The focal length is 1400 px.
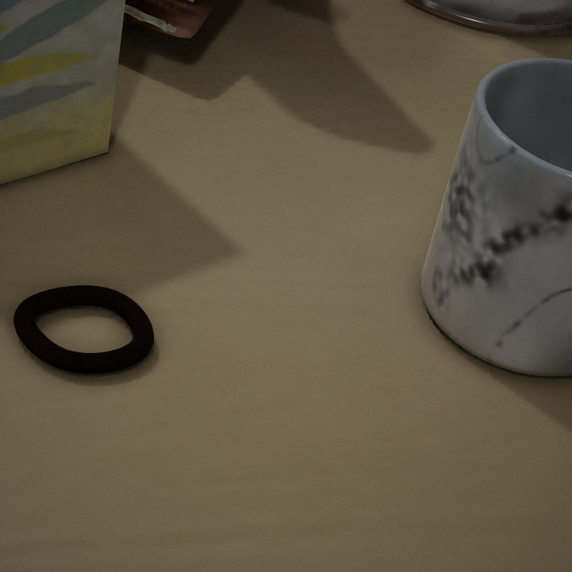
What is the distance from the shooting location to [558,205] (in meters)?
0.54

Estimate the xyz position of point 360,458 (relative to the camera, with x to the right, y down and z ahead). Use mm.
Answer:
(29, 66, 540)

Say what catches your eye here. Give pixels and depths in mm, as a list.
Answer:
- paper towel holder (426, 6): 829 mm
- black ring (60, 358): 545 mm

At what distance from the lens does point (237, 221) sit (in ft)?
2.11

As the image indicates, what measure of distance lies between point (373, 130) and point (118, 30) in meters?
0.16

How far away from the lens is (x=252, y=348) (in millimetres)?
578

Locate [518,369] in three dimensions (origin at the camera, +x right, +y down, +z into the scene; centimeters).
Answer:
(9.7, 3.5, 58.8)

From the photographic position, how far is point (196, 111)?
709 millimetres

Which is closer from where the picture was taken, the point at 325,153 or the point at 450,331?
the point at 450,331

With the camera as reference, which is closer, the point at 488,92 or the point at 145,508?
the point at 145,508

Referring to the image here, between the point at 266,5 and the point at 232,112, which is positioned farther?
the point at 266,5

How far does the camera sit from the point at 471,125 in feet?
1.85

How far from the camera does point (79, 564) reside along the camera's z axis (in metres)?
0.48

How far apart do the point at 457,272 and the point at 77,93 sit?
0.624 ft

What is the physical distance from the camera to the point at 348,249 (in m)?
0.64

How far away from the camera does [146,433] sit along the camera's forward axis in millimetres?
532

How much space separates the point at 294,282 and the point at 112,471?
0.14 m

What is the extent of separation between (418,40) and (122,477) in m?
0.38
